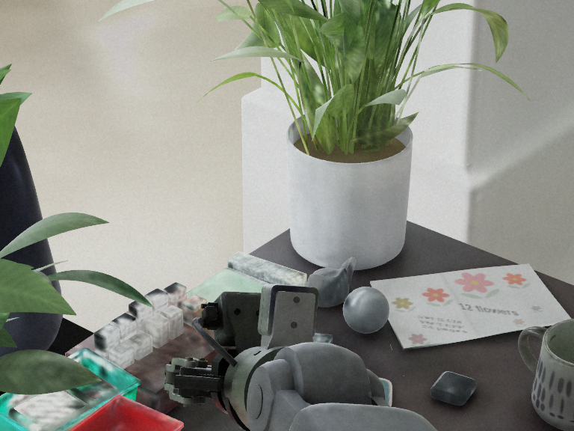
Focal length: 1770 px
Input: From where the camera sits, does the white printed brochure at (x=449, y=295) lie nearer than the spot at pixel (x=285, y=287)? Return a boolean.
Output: false
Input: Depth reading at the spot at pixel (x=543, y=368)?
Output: 193 cm
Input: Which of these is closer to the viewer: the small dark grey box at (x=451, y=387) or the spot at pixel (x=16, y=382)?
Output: the spot at pixel (x=16, y=382)
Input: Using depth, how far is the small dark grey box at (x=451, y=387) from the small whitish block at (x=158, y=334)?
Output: 34 cm
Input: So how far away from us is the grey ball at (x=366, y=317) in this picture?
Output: 207 cm
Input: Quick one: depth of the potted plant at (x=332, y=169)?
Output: 215 cm
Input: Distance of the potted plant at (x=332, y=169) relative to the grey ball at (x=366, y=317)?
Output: 20 cm
